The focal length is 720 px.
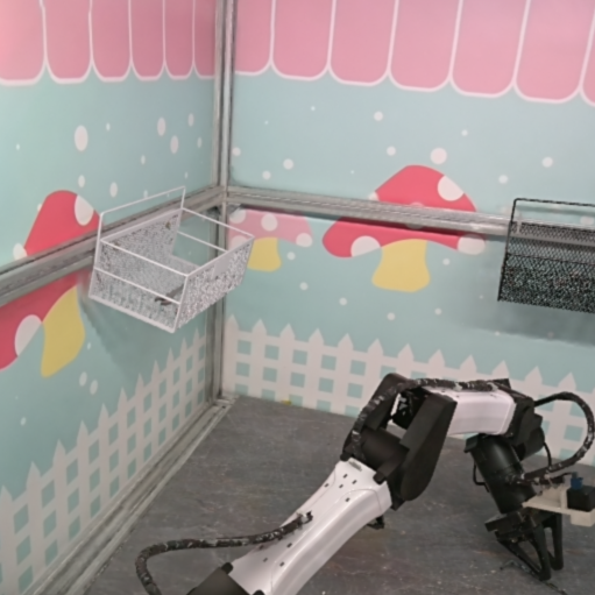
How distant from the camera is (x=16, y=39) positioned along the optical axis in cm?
79.6

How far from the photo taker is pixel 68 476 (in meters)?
1.021

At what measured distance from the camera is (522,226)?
1242 millimetres

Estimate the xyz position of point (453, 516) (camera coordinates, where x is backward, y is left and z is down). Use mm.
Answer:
(-1136, -249, 349)

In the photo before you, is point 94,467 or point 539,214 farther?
point 539,214

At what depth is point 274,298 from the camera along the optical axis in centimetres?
145.0

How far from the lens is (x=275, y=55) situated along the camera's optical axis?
1313 mm

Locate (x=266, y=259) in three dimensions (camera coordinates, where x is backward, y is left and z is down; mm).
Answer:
(-1430, 62, -75)

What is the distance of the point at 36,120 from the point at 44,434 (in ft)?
1.313

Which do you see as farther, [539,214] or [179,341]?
[179,341]

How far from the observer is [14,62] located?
2.617 feet

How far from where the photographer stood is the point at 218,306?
1449mm

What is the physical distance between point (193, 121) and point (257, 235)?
0.259 meters

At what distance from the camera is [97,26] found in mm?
946

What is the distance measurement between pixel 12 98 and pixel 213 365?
31.42 inches

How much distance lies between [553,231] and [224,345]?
0.677m

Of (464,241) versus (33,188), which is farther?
(464,241)
